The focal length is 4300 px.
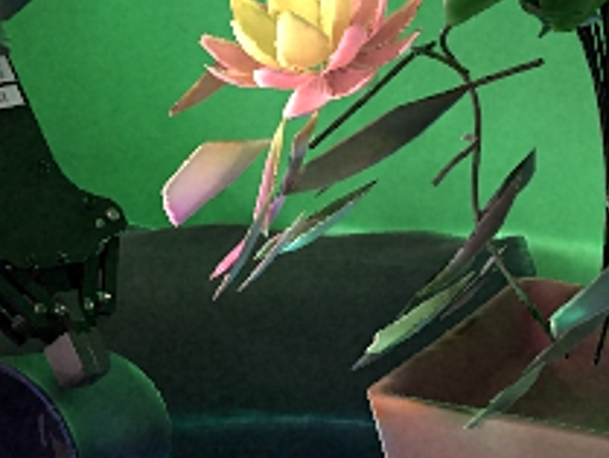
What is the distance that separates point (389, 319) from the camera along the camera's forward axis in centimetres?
195.3

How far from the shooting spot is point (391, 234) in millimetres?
2062

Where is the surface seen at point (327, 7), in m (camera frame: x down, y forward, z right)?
(-0.080, 1.559, 0.008)

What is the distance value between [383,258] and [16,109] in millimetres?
283

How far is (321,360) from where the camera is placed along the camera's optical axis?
6.287 feet

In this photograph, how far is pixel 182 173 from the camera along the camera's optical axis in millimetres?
1585

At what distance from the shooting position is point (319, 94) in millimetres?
1538

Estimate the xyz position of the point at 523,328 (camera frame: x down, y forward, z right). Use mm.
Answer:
(39, 1700, 86)

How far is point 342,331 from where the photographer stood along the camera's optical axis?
1.943 m

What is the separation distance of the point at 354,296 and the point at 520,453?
399 mm

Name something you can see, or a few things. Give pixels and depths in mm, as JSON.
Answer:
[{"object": "dark mug", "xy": [13, 439], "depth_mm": 1858}]

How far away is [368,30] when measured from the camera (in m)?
1.544

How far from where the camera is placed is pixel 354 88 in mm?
1515
